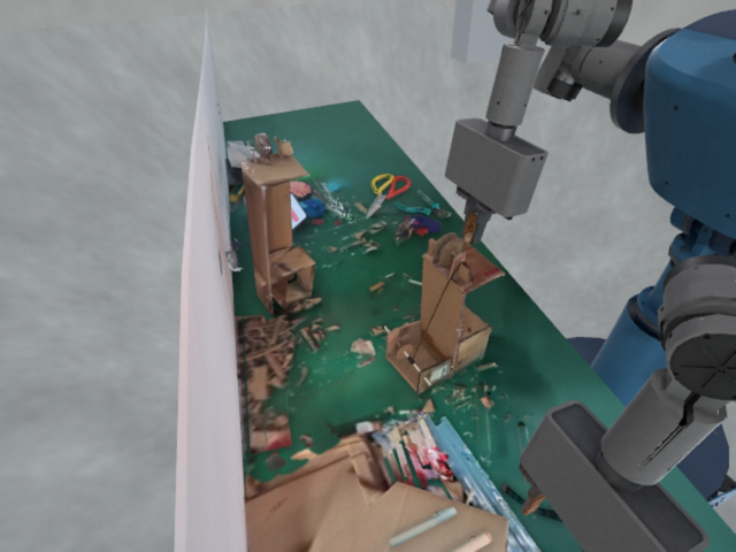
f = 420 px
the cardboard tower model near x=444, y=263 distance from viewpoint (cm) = 61.4
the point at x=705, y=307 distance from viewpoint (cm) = 27.4
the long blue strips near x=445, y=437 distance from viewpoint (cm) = 65.3
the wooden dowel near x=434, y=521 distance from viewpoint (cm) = 55.1
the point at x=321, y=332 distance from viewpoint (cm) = 82.7
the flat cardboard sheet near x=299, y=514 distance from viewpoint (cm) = 57.5
